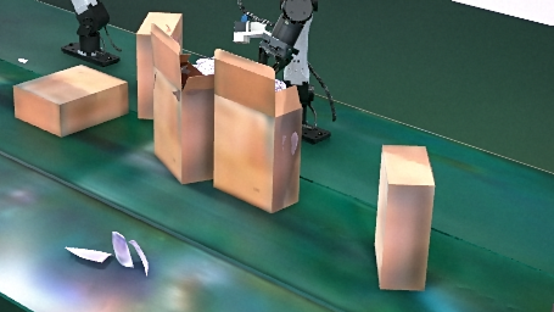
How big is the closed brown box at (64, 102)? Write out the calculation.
True span ≈ 30.7 cm
Edge pixels: (16, 118), (127, 83)
Span in pixels = √((127 − 16)² + (118 − 83)²) = 116 px
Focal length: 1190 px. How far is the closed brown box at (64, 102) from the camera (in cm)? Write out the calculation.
Distance from the camera = focal length × true span ÷ span in pixels = 1190 × 30.7 ÷ 116 = 314.9 cm
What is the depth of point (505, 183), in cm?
284.1
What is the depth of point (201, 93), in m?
2.732
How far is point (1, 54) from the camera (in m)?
3.593
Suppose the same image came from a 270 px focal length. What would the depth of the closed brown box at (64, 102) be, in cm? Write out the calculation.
Distance from the camera = focal length × true span ÷ span in pixels = 270 × 30.7 ÷ 116 = 71.5 cm
